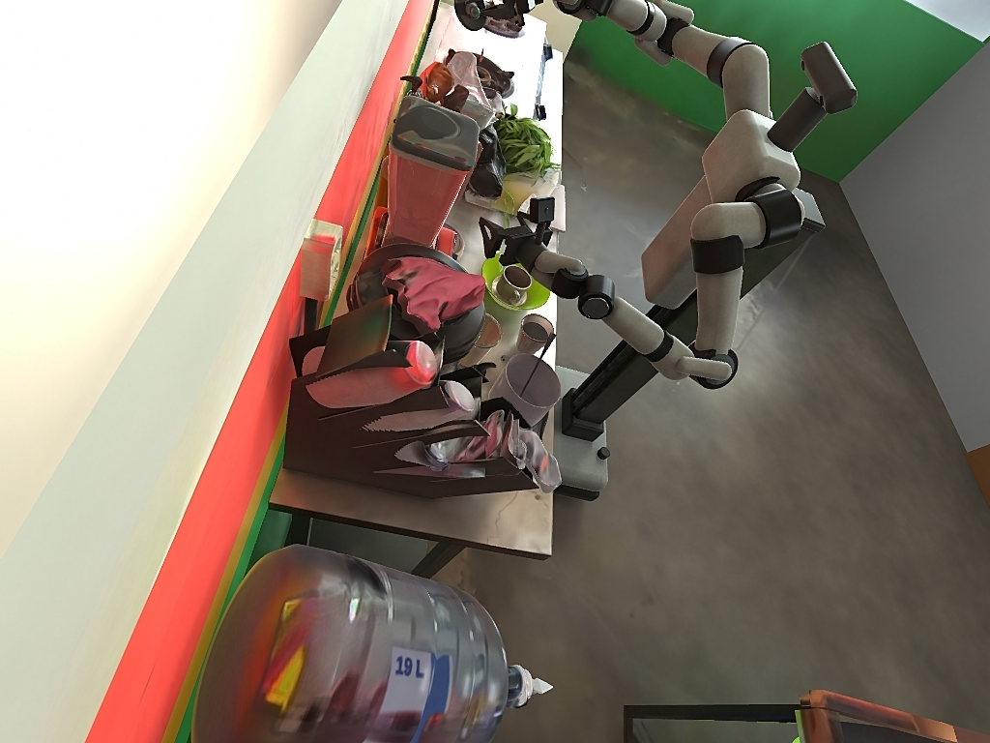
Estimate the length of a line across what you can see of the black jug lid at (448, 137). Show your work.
Physical span ≈ 13.1 cm
Opposite edges: (396, 119), (477, 147)
Span in the image = √((477 − 396)² + (147 − 119)²) = 86 px
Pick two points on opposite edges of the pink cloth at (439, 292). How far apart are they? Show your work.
Physical span ≈ 10.9 cm
Opposite edges: (419, 257), (455, 318)
Span in the image = √((455 − 419)² + (318 − 257)²) = 71 px
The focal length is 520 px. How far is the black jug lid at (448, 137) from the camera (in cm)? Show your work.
Distance from the camera = focal length × physical span / span in the image = 520 × 13.1 / 86 = 79.2 cm
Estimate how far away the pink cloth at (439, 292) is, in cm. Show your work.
Distance from the camera = focal length × physical span / span in the image = 520 × 10.9 / 71 = 79.8 cm
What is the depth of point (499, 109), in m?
1.360
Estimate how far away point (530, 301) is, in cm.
127.9
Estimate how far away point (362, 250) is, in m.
1.202
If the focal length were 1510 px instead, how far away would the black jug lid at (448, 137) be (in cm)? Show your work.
Distance from the camera = focal length × physical span / span in the image = 1510 × 13.1 / 86 = 230.0 cm
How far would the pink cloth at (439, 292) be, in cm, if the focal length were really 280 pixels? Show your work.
Distance from the camera = focal length × physical span / span in the image = 280 × 10.9 / 71 = 43.0 cm
